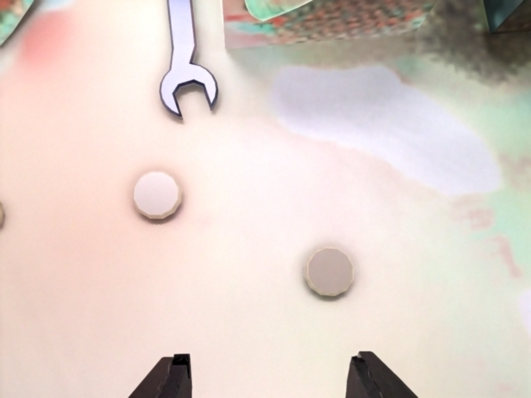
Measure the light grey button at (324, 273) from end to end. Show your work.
Real size ~ 1.6 cm
Endpoints: (307, 282), (351, 260)
Apparent size = sqrt((351 - 307)**2 + (282 - 260)**2) = 49 px
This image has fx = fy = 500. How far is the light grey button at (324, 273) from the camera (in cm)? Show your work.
Distance from the camera = focal length * real size / apparent size = 500 * 1.6 / 49 = 16.3 cm
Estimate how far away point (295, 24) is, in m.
0.17
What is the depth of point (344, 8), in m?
0.16
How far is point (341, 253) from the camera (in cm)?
16.5
